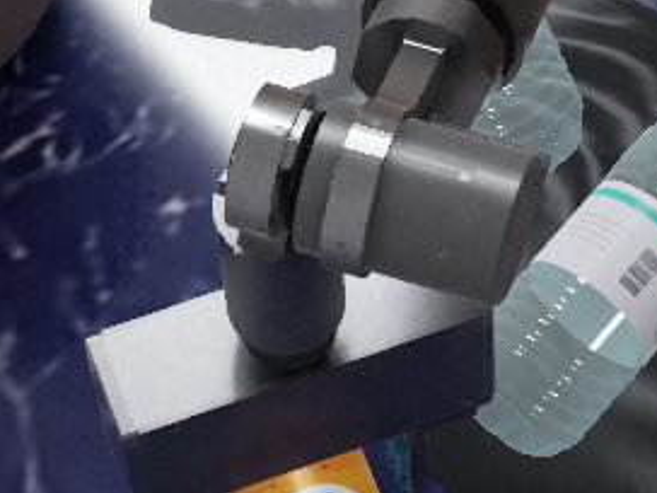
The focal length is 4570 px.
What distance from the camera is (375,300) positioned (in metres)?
1.67

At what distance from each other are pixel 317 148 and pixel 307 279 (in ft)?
0.27

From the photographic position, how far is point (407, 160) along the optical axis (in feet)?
4.96

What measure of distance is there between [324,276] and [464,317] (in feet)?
0.29

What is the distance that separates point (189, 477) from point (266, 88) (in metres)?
0.22

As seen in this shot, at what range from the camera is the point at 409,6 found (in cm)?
157.1

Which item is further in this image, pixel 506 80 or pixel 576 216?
pixel 576 216

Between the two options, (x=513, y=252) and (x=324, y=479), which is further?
(x=324, y=479)

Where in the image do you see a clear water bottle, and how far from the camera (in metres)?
(607, 279), 1.869 metres

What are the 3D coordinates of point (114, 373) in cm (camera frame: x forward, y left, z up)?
(166.0, 7.8, -4.6)

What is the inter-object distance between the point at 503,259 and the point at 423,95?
0.07m

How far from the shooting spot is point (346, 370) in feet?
5.46

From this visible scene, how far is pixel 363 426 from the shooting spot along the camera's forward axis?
5.630 ft

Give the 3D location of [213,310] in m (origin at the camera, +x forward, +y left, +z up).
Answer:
(1.670, 0.042, -0.023)

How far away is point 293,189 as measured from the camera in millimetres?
1522

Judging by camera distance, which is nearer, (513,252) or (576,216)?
(513,252)

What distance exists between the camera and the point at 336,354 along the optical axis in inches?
65.36

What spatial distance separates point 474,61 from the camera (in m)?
1.57
